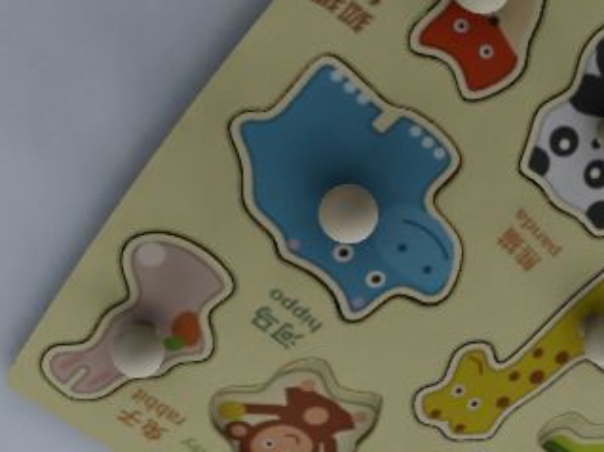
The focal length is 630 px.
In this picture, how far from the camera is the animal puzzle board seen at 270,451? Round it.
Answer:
The depth is 17 cm.
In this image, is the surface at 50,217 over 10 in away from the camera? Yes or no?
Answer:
no
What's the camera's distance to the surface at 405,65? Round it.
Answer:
13 cm or so.
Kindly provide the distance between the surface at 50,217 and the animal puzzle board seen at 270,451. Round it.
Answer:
9 cm
